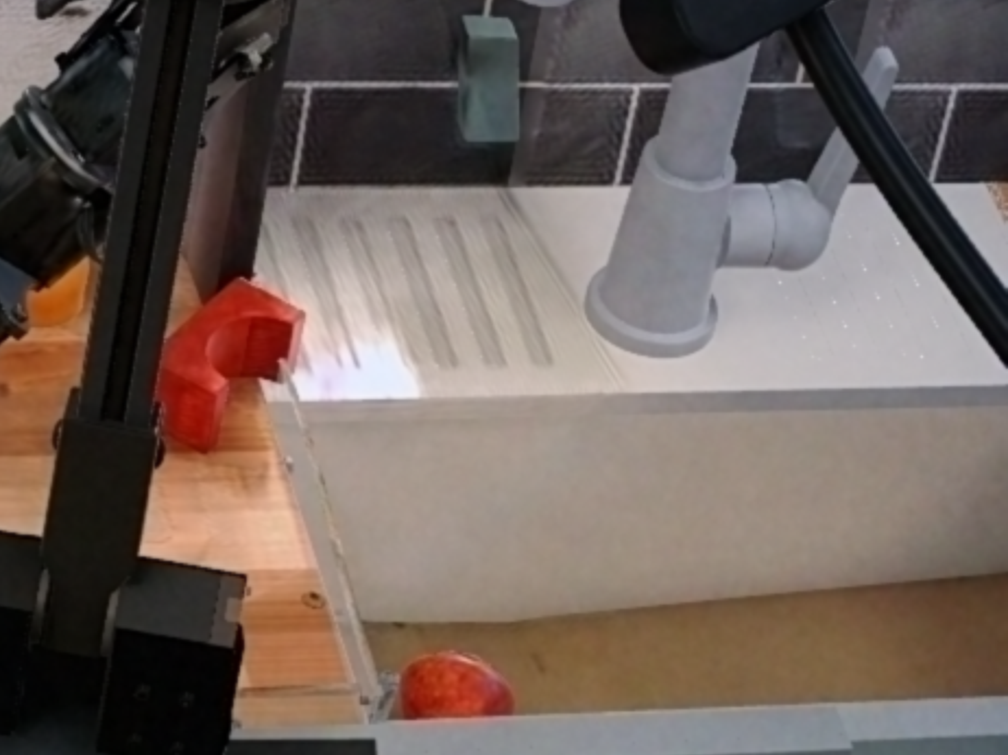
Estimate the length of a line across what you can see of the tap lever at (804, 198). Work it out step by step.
True span ≈ 2.8 cm
Edges: (764, 183), (835, 210)
Apparent span = √((835 − 764)² + (210 − 183)²) = 76 px
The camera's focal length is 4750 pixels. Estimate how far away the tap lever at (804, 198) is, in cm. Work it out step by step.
Distance = focal length × true span ÷ apparent span = 4750 × 2.8 ÷ 76 = 175.0 cm
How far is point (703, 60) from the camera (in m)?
1.176
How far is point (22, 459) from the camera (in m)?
1.638
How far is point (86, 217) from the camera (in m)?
1.525
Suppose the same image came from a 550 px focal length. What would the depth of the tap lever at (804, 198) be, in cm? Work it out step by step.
Distance = focal length × true span ÷ apparent span = 550 × 2.8 ÷ 76 = 20.3 cm
